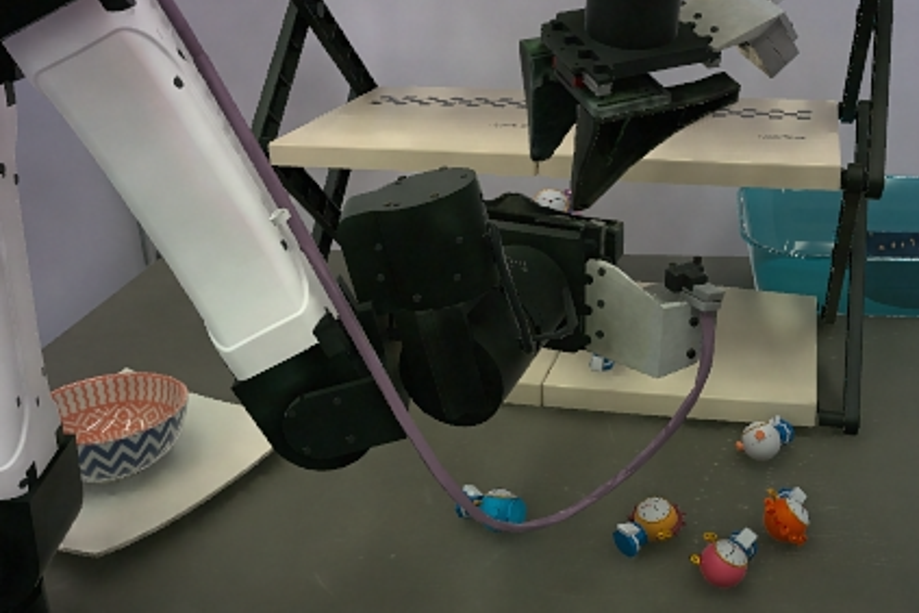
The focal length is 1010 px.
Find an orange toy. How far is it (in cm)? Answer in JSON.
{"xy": [789, 524], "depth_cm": 68.0}
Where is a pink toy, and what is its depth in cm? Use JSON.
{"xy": [731, 568], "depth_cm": 63.8}
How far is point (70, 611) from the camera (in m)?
0.643
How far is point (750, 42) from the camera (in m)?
0.625
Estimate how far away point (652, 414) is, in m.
0.851
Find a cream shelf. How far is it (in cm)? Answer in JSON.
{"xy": [765, 338], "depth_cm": 93.3}
